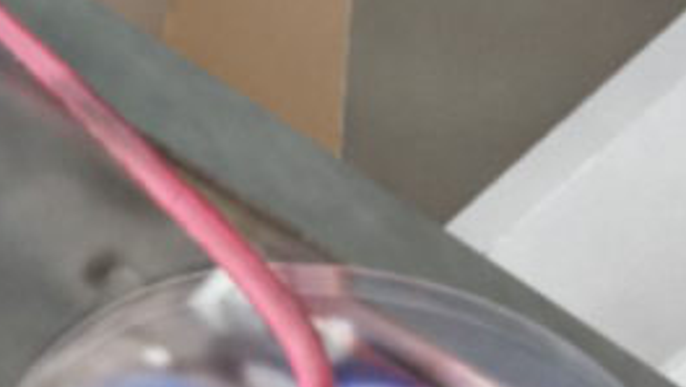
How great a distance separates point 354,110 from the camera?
1.536 metres

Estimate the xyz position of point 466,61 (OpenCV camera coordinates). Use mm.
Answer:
(101, -108, 1503)

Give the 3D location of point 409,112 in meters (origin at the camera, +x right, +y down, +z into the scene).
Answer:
(0.056, -0.067, 1.535)

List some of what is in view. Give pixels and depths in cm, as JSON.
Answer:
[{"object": "pink-red wire", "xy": [76, 99], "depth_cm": 25.2}]

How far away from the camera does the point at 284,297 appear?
0.254 meters

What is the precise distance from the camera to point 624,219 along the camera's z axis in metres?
1.486

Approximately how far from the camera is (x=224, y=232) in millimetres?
254

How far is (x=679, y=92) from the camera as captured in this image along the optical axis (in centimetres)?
141.0

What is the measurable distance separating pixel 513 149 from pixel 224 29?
1.147 metres

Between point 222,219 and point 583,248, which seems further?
point 583,248

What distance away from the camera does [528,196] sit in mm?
1505

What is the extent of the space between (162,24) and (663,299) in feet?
3.861

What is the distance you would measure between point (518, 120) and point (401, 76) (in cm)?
10.7

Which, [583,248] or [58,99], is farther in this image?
[583,248]

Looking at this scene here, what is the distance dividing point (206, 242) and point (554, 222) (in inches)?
49.26

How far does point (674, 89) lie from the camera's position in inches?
55.54

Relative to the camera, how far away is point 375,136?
61.06 inches
